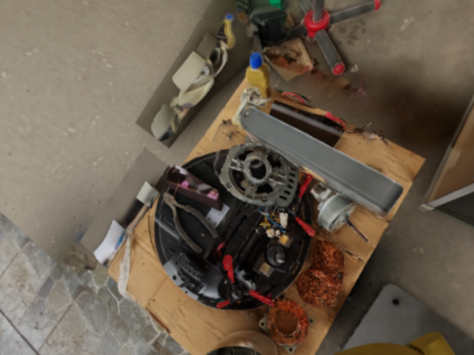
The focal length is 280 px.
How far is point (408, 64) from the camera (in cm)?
113.4
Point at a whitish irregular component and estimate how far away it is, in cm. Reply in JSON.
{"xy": [248, 96], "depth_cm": 63.5}
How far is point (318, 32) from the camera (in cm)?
122.0
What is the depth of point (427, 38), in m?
1.15
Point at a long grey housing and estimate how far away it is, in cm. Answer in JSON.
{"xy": [381, 202], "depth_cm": 45.0}
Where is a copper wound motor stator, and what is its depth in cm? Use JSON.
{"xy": [302, 317], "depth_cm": 51.1}
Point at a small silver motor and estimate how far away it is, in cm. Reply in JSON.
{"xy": [329, 204], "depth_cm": 53.5}
